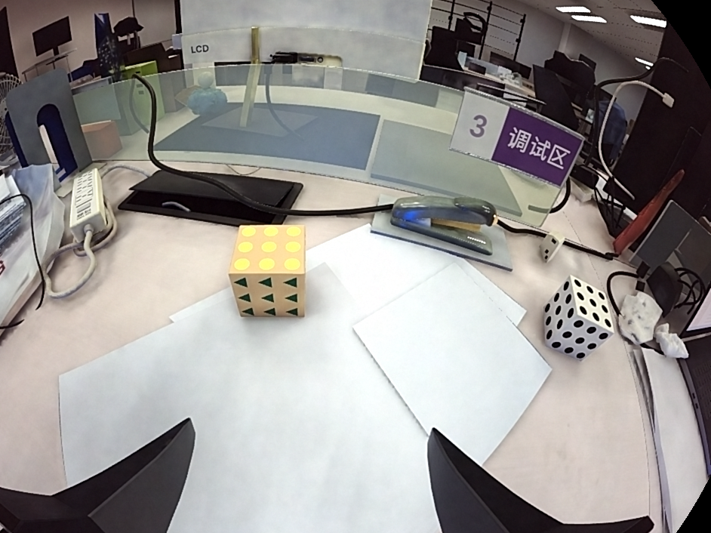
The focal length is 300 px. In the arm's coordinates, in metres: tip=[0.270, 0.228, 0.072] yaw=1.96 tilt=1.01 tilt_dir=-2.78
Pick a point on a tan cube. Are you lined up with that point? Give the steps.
Tan cube: at (281, 286)
Where the gripper would land if lowered straight down: (306, 470)
Gap right in the picture ~ -0.026 m
Gap up in the picture ~ 0.126 m
Picture right, in the arm's axes = (cos(yaw), sin(yaw)) = (cos(1.96), sin(1.96)) = (-0.379, 0.925)
Picture up, in the arm's axes = (-sin(yaw), cos(yaw)) = (-0.925, -0.379)
Move = gap right * picture right + gap up * picture up = -0.026 * (-0.379, 0.925) + 0.126 * (-0.925, -0.379) = (-0.107, -0.072) m
New position = tip + move = (0.270, 0.228) + (-0.107, -0.072) = (0.163, 0.156) m
Length of the move = sqrt((-0.107)**2 + (-0.072)**2) = 0.129 m
Lined up (within 0.02 m)? 0.129 >= 0.02, so no
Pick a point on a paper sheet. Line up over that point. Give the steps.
Paper sheet: at (435, 343)
Where the gripper would land if lowered straight down: (306, 470)
Gap right in the picture ~ 0.107 m
Gap up in the picture ~ 0.105 m
Picture right, in the arm's axes = (cos(yaw), sin(yaw)) = (cos(1.96), sin(1.96)) = (-0.379, 0.925)
Picture up, in the arm's axes = (-sin(yaw), cos(yaw)) = (-0.925, -0.379)
Move = gap right * picture right + gap up * picture up = 0.107 * (-0.379, 0.925) + 0.105 * (-0.925, -0.379) = (-0.138, 0.059) m
New position = tip + move = (0.270, 0.228) + (-0.138, 0.059) = (0.132, 0.287) m
Length of the move = sqrt((-0.138)**2 + 0.059**2) = 0.150 m
Lined up to begin with (within 0.02 m)? 0.150 >= 0.02, so no
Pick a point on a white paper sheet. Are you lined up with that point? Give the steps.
White paper sheet: at (367, 260)
Where the gripper would land if lowered straight down: (306, 470)
Gap right in the picture ~ 0.051 m
Gap up in the picture ~ 0.203 m
Picture right, in the arm's axes = (cos(yaw), sin(yaw)) = (cos(1.96), sin(1.96)) = (-0.379, 0.925)
Picture up, in the arm's axes = (-sin(yaw), cos(yaw)) = (-0.925, -0.379)
Move = gap right * picture right + gap up * picture up = 0.051 * (-0.379, 0.925) + 0.203 * (-0.925, -0.379) = (-0.207, -0.030) m
New position = tip + move = (0.270, 0.228) + (-0.207, -0.030) = (0.063, 0.198) m
Length of the move = sqrt((-0.207)**2 + (-0.030)**2) = 0.209 m
Lined up (within 0.02 m)? 0.209 >= 0.02, so no
